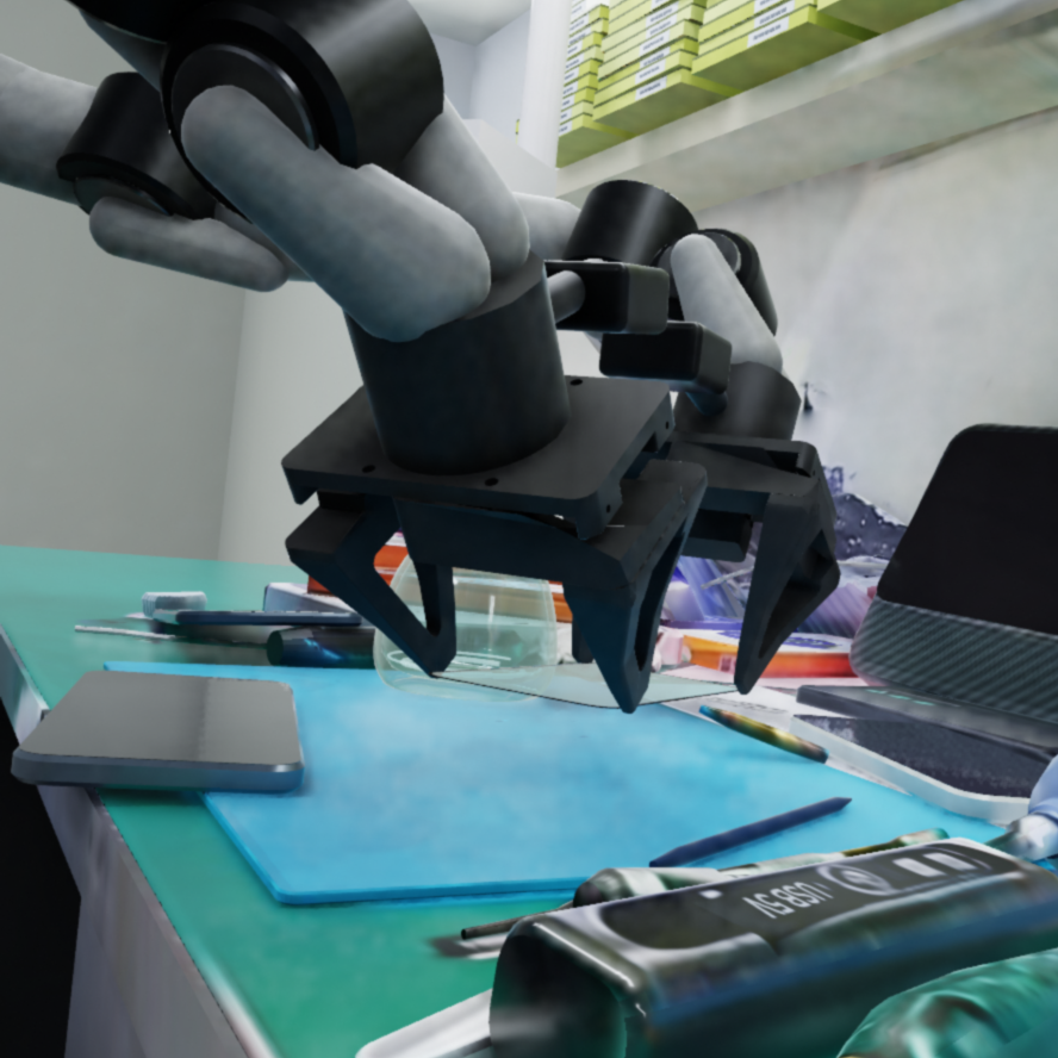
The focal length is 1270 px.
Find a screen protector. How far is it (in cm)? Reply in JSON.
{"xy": [577, 685], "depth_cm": 45.7}
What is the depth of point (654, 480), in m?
0.390
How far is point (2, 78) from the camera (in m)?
0.707
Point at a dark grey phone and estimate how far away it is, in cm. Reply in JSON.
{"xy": [110, 722], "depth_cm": 37.1}
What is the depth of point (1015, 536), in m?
0.699
